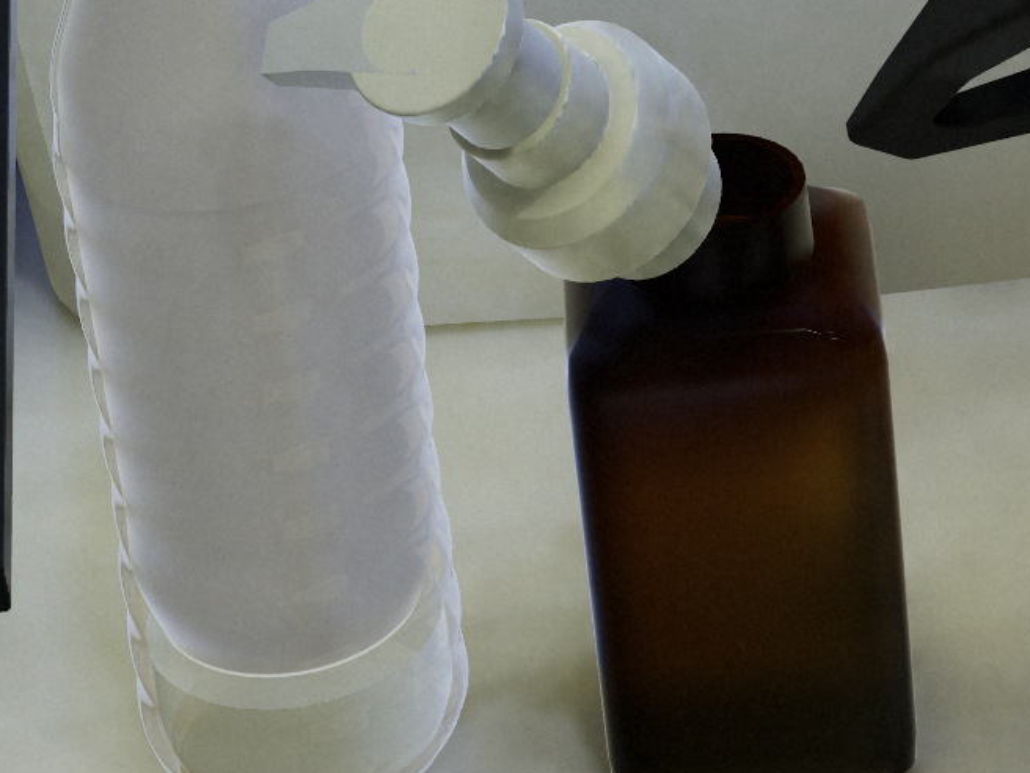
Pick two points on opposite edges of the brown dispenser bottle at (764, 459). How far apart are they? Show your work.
Real size ≈ 5.8 cm
Opposite edges: (576, 477), (894, 447)
Size in pixels = √((894 - 576)² + (477 - 447)²) = 319 px
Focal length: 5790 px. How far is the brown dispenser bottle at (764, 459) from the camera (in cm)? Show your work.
Depth = focal length · real size / size in pixels = 5790 · 5.8 / 319 = 105.3 cm
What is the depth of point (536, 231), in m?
0.994
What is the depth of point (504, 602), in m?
1.143
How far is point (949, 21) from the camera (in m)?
0.892
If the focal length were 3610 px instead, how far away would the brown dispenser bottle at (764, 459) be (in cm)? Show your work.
Depth = focal length · real size / size in pixels = 3610 · 5.8 / 319 = 65.6 cm
